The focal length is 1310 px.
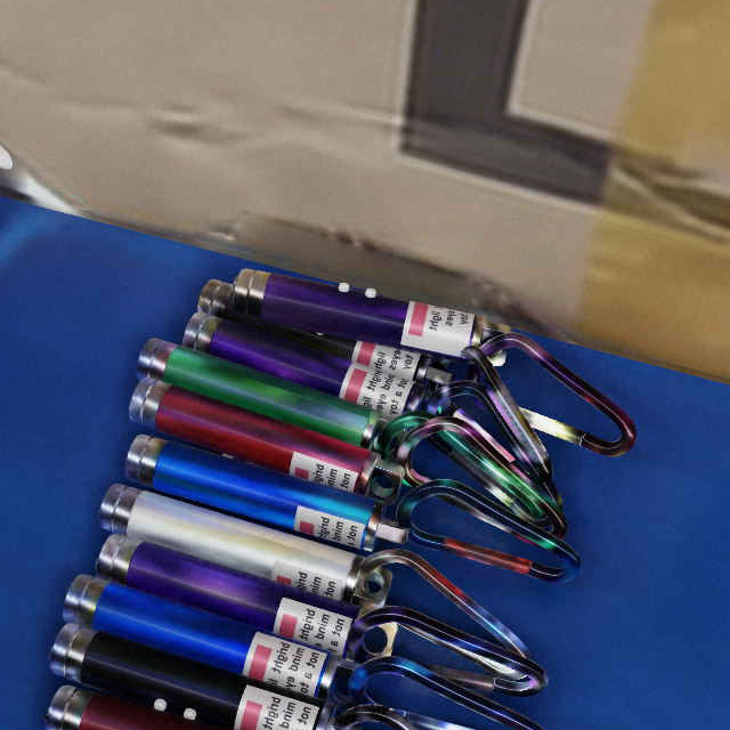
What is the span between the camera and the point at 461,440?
1.057 feet

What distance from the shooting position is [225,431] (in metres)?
0.33

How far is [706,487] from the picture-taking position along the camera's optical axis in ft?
1.11

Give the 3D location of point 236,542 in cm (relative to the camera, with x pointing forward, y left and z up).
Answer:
(30.6, 3.0, -4.2)

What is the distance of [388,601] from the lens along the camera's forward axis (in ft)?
1.03

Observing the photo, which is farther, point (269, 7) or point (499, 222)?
point (499, 222)

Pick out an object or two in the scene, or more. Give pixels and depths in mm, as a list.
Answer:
- purple cylinder (308, 313): 336 mm
- blue cylinder (240, 640): 291 mm

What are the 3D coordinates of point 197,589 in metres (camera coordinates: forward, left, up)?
(0.299, 0.038, -0.052)

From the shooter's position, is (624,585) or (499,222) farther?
(499,222)

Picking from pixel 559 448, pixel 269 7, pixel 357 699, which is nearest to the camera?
pixel 357 699

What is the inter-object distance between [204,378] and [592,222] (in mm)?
105

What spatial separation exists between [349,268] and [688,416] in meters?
0.10

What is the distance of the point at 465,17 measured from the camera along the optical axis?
30.4 cm

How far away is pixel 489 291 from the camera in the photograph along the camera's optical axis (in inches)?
14.05

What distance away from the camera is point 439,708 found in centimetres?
29.8

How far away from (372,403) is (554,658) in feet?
0.26

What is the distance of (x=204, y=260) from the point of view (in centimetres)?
37.2
